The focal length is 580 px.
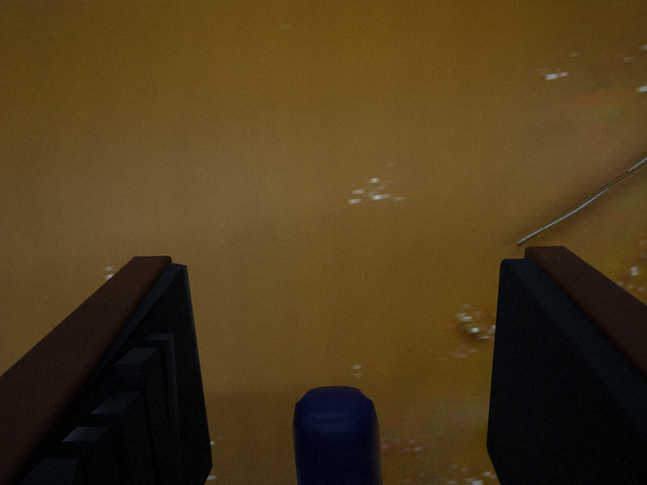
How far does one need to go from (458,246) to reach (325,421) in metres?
0.114

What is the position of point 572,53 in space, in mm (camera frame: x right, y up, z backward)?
(70, 53, -162)

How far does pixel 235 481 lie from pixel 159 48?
0.132 m

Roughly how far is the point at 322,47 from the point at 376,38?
0.015 m

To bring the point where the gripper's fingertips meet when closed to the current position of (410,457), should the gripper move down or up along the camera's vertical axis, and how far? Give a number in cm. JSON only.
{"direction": "down", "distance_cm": 5.3}

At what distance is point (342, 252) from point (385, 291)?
0.017 meters

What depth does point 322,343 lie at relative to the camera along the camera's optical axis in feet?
0.572

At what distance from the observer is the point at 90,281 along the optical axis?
0.567 feet

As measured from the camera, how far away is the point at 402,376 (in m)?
0.175

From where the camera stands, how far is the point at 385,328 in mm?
173

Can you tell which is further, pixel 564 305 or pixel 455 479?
pixel 455 479

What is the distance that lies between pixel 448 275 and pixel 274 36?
0.280 feet

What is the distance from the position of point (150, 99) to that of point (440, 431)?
0.432 feet

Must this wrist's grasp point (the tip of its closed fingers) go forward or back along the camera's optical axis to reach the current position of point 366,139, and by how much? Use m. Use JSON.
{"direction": "forward", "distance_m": 0.099}

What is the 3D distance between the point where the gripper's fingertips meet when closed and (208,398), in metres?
0.121

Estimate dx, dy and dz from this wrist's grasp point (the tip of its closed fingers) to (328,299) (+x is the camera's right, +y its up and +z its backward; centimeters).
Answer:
(-0.2, -0.3, -10.5)

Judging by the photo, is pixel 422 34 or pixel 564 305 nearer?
pixel 564 305

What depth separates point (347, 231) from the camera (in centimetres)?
17.0

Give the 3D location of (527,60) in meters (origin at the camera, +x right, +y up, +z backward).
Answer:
(0.057, 0.051, -0.162)

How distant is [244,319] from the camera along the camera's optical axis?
174 millimetres

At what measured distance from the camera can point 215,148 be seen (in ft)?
0.548

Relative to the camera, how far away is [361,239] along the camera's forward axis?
0.170 m

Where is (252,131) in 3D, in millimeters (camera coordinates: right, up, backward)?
(-21, 32, -166)

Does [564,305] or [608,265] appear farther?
[608,265]

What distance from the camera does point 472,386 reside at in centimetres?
17.5
